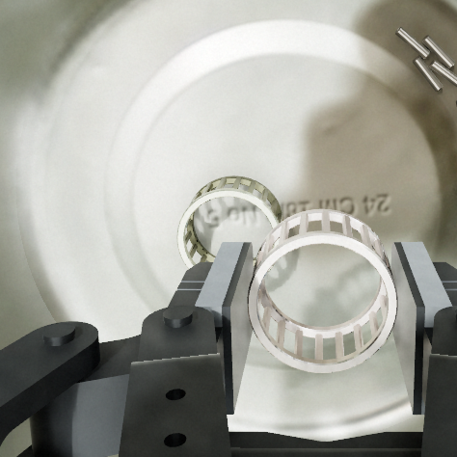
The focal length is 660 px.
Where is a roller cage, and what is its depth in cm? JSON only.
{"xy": [199, 198], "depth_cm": 20.7}
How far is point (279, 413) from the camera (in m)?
0.248
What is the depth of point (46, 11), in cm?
20.2
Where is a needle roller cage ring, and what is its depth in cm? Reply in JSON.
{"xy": [383, 267], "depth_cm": 14.3}
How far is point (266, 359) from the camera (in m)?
0.241
